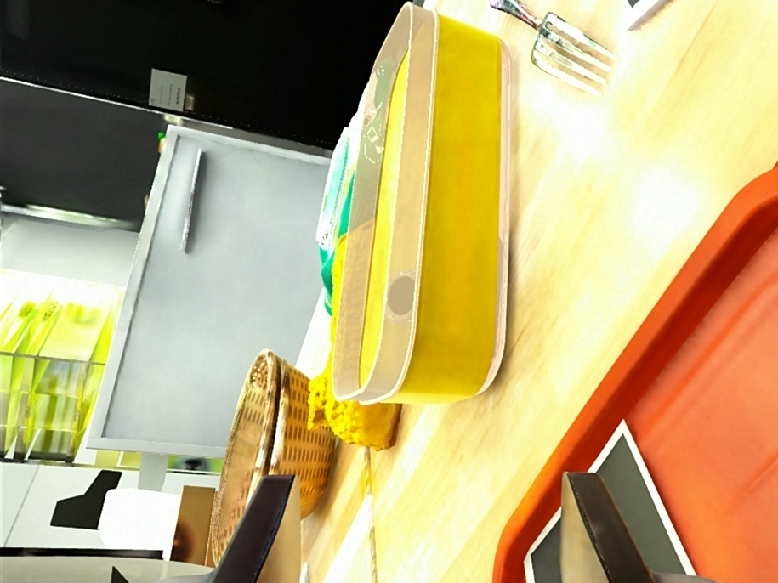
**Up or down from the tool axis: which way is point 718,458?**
down

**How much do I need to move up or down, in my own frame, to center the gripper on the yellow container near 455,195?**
0.050 m up

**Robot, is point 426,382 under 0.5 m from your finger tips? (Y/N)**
Y

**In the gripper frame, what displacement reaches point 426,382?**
0.004 m left, then 0.040 m down, then 0.199 m forward

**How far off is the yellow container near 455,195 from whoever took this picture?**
0.351 m

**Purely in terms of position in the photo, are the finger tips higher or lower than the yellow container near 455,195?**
lower

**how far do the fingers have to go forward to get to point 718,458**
0.071 m

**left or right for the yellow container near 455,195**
right

